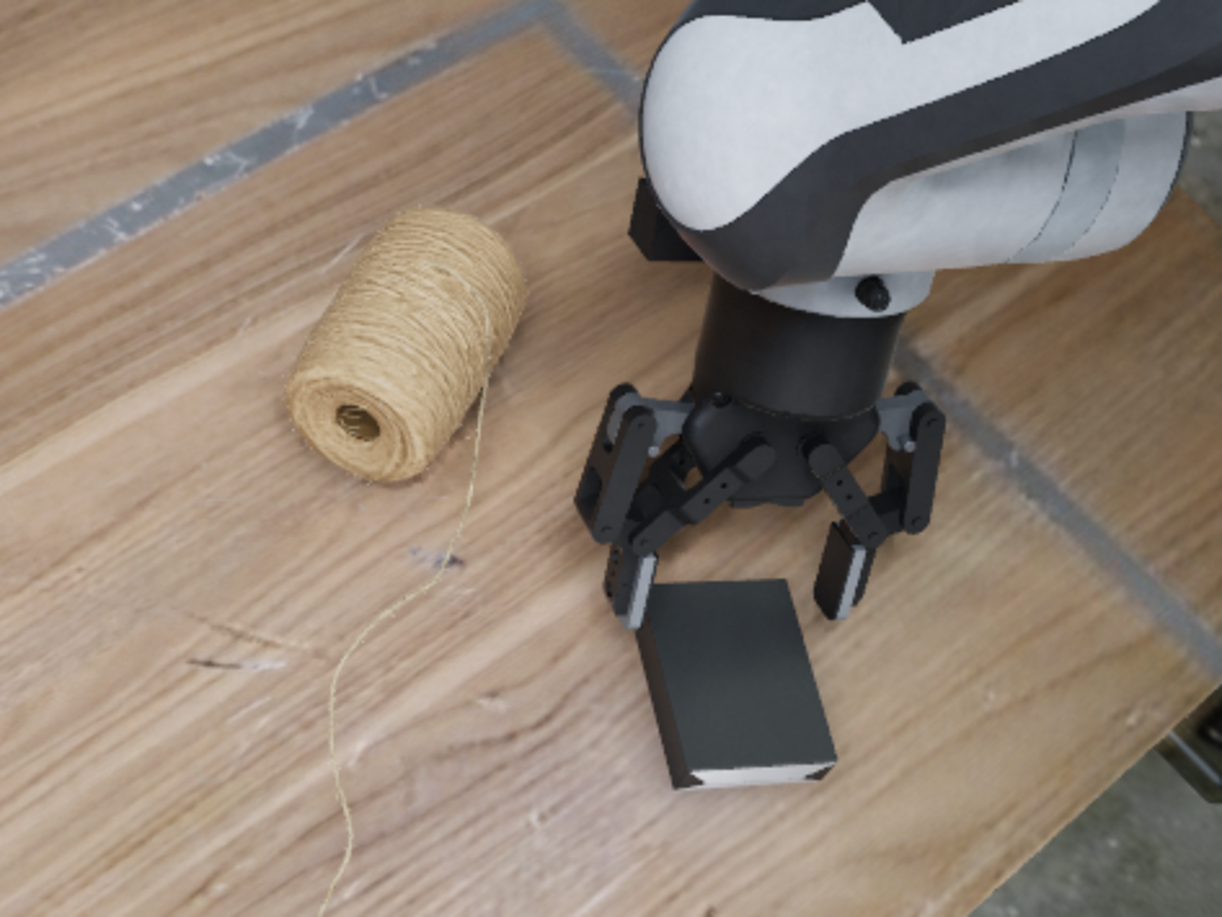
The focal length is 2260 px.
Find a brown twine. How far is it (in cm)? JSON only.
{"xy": [406, 344], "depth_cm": 91.9}
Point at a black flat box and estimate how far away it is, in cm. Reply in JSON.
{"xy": [724, 662], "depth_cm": 94.1}
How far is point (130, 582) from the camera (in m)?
0.913
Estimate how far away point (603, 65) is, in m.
1.132
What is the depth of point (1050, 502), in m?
1.057
